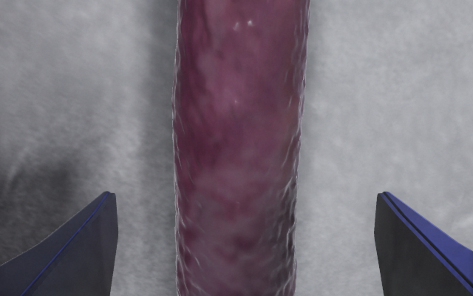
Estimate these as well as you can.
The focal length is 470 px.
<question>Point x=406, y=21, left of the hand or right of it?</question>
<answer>Right</answer>
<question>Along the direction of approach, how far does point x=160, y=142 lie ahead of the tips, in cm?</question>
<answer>About 4.0 centimeters</answer>
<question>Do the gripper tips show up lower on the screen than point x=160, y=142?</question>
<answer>Yes</answer>
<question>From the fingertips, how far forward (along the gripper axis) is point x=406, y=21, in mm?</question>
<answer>About 29 millimeters</answer>
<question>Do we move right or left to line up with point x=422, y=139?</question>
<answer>Right</answer>
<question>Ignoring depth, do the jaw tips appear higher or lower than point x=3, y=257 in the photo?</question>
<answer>Higher</answer>
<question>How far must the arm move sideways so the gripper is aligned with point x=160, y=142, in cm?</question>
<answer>2.7 centimeters left</answer>
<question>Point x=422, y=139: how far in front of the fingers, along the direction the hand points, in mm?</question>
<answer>About 40 millimeters</answer>
